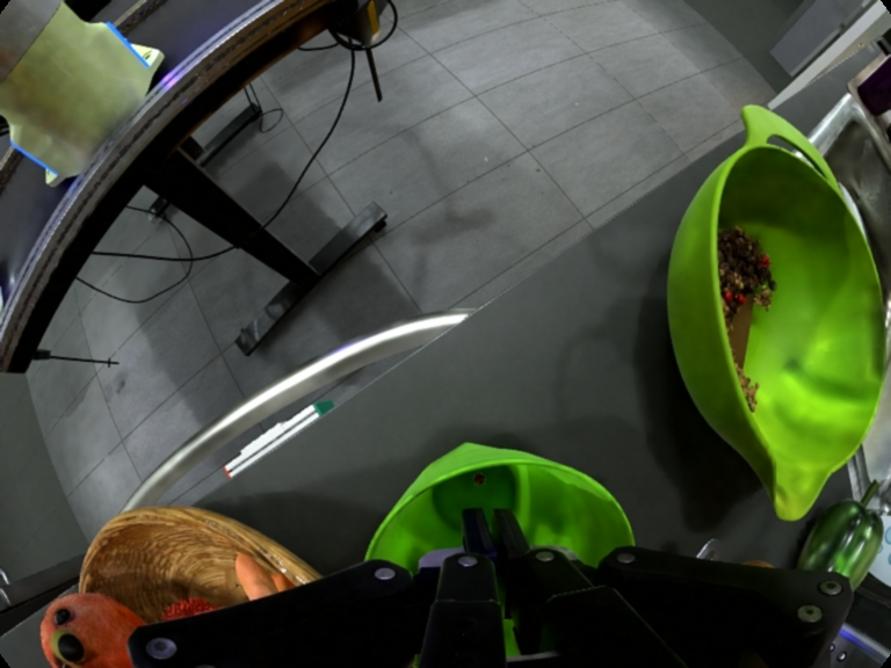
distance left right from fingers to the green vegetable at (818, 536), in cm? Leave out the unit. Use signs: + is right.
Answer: +29.4
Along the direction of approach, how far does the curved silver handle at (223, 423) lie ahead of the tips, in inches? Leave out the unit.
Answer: 6.6
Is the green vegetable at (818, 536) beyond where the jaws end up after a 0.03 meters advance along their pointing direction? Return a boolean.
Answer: True
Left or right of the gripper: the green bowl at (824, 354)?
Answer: right
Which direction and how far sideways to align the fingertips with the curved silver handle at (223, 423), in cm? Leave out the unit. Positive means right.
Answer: -20.8
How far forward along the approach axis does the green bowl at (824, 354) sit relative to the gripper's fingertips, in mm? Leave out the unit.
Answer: 55
